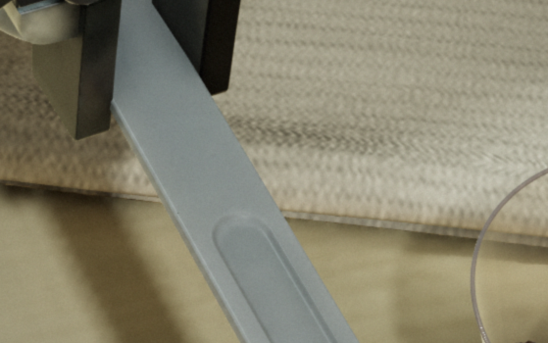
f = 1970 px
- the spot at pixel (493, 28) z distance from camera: 57.9 centimeters
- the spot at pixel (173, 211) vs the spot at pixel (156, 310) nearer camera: the spot at pixel (173, 211)
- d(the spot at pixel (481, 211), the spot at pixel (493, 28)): 7.2 centimeters
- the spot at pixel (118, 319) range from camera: 51.5 centimeters
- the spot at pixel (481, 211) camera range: 53.0 centimeters
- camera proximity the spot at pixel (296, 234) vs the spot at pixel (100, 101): the spot at pixel (100, 101)
